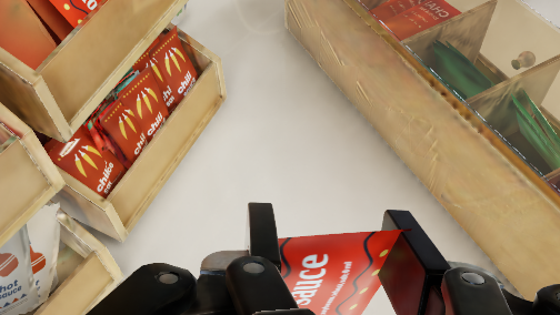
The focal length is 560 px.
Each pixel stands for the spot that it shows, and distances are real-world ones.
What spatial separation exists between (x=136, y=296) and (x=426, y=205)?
362mm

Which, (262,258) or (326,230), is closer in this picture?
(262,258)

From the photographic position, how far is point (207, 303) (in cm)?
11.8

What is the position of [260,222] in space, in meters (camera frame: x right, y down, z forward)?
(-0.005, 0.018, 0.152)

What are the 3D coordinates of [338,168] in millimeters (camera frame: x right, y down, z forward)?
(47, 9, 463)

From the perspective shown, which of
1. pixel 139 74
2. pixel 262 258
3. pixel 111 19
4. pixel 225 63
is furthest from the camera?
pixel 225 63

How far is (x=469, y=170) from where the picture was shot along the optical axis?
0.39m

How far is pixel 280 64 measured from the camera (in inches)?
20.94

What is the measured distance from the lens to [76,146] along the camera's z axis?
396 millimetres

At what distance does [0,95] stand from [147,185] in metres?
0.15

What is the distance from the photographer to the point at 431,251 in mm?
146

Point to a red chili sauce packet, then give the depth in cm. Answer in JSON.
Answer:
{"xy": [148, 94], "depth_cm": 42.5}

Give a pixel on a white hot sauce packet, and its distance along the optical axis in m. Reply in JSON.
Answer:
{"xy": [43, 225], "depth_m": 0.353}

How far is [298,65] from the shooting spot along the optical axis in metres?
0.53

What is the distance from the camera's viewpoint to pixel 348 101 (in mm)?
504

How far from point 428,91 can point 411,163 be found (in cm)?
8.2

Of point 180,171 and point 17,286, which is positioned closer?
point 17,286

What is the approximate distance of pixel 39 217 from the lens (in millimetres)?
351
